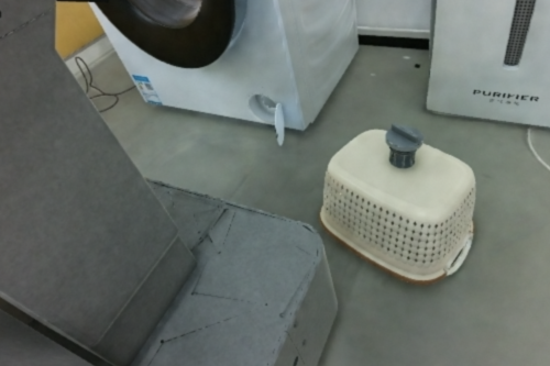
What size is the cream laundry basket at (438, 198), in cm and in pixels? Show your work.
Physical size ≈ 30.9 cm
Opposite edges: (326, 171), (472, 239)
Size in the image = √((472 − 326)² + (239 − 171)²) = 161 px
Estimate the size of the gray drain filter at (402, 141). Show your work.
Physical size ≈ 7.8 cm
Opposite edges: (392, 165), (409, 126)
Size in the image = √((409 − 392)² + (165 − 126)²) = 43 px
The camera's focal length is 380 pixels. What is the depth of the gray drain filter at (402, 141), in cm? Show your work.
Distance from the camera = focal length × physical size / size in the image = 380 × 7.8 / 43 = 68.9 cm
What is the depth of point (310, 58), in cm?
100.6
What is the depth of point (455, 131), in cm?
98.9
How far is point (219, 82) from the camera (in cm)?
105.4
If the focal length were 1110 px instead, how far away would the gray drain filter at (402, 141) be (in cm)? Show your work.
Distance from the camera = focal length × physical size / size in the image = 1110 × 7.8 / 43 = 201.3 cm
